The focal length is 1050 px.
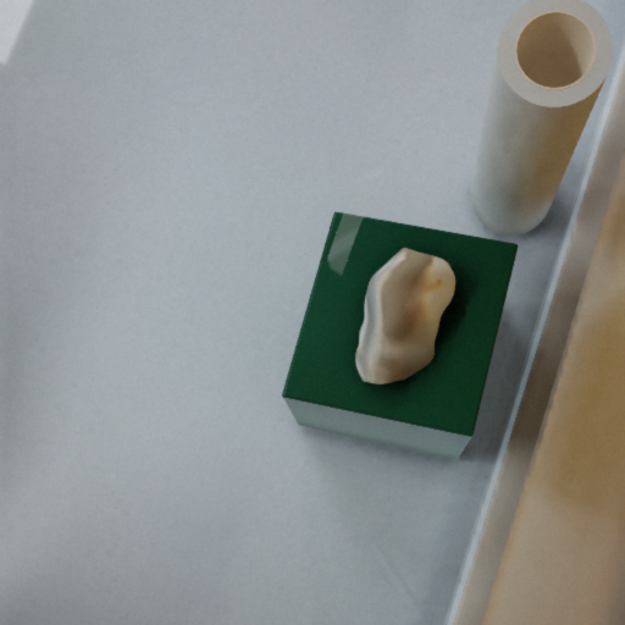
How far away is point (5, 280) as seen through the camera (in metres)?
0.733

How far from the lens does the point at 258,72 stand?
29.80 inches

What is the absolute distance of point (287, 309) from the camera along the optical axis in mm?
714

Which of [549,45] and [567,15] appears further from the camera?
[549,45]

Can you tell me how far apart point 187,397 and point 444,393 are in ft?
0.667

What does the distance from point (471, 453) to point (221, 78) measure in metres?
0.318

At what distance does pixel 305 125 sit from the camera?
2.444 feet

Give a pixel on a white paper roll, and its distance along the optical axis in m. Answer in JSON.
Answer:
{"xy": [570, 75], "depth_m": 0.566}

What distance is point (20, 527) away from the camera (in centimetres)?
69.2

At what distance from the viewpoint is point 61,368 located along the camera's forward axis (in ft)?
2.347

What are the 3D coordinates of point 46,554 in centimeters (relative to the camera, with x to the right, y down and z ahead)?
(-17.3, 15.8, 68.6)

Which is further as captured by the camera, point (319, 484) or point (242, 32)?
point (242, 32)

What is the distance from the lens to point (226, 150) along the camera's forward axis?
29.31 inches

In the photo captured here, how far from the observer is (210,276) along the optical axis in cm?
72.3

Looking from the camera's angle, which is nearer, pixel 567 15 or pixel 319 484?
pixel 567 15

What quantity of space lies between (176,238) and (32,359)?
12.8 cm

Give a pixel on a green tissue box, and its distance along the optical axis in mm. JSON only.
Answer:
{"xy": [451, 415], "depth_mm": 571}

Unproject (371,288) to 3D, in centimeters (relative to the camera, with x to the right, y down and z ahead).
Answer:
(3.2, -1.3, 57.0)

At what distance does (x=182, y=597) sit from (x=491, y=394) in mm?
239
